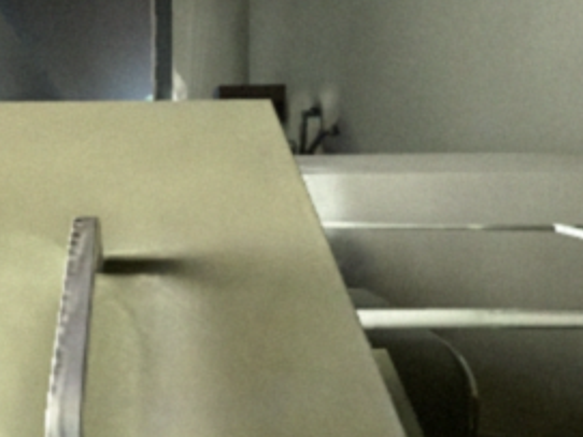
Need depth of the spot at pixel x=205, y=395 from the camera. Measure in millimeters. 173
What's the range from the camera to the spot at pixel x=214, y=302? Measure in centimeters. 20.2
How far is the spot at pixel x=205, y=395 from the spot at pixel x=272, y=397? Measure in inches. 0.8
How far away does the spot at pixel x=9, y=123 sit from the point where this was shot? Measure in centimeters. 26.8
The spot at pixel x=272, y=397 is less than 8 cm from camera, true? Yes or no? No.
